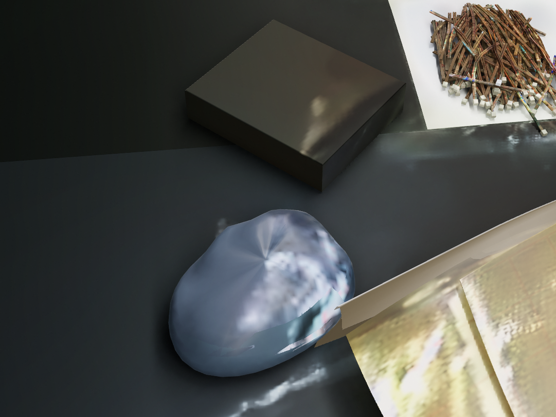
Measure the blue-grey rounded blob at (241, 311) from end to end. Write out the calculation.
Real size ≈ 12.6 cm
Endpoints: (185, 362), (329, 233)
Apparent size = √((329 - 185)² + (362 - 233)²) = 193 px
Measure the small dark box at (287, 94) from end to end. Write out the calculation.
Real size ≈ 13.5 cm
Endpoints: (223, 59), (371, 141)
Apparent size = √((371 - 223)² + (141 - 59)²) = 169 px
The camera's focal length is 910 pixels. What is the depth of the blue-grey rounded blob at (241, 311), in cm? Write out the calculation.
Distance from the camera = focal length · real size / apparent size = 910 · 12.6 / 193 = 59.4 cm
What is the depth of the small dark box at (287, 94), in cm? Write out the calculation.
Distance from the camera = focal length · real size / apparent size = 910 · 13.5 / 169 = 72.7 cm
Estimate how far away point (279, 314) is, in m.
0.553
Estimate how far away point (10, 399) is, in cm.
55.6
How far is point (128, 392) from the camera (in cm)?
56.0
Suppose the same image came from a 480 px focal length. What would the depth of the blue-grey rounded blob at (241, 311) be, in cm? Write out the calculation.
Distance from the camera = focal length · real size / apparent size = 480 · 12.6 / 193 = 31.3 cm
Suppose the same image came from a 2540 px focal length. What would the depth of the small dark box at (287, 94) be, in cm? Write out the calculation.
Distance from the camera = focal length · real size / apparent size = 2540 · 13.5 / 169 = 202.9 cm
